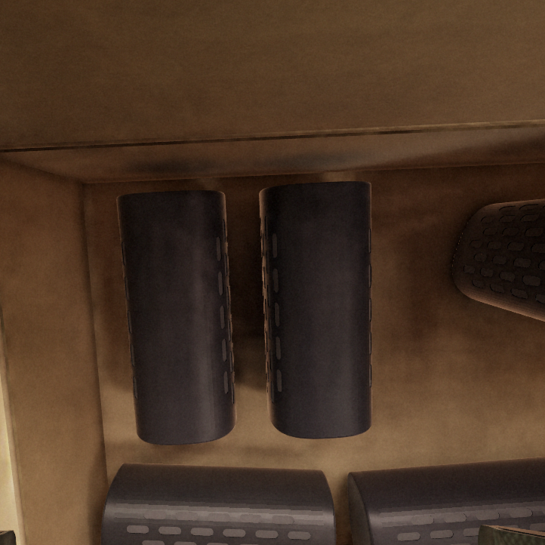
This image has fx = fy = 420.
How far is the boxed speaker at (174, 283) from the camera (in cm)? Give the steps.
Real size ~ 20.1 cm
Opposite edges: (170, 191), (183, 444)
Size in pixels = sqrt((183 - 170)**2 + (444 - 191)**2) = 253 px
Depth = focal length * real size / size in pixels = 420 * 20.1 / 253 = 33.4 cm
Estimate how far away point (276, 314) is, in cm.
34.2
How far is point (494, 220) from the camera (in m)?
0.367
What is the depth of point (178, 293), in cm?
32.7
